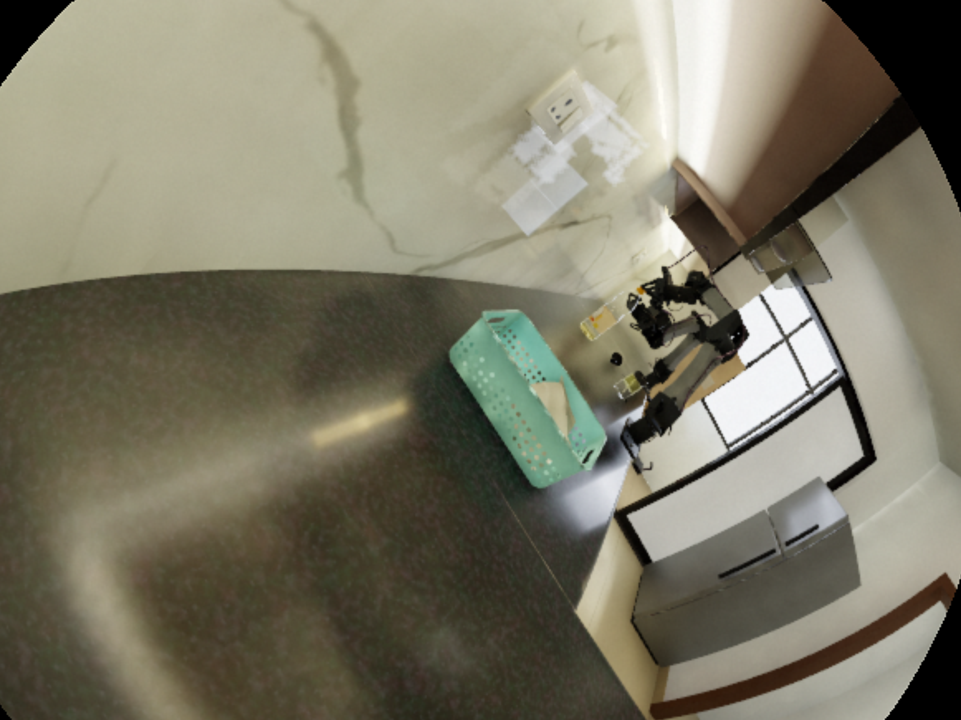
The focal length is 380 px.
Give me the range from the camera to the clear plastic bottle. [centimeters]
~126.9cm
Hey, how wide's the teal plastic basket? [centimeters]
~24.6cm
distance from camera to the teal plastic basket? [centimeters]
~50.0cm
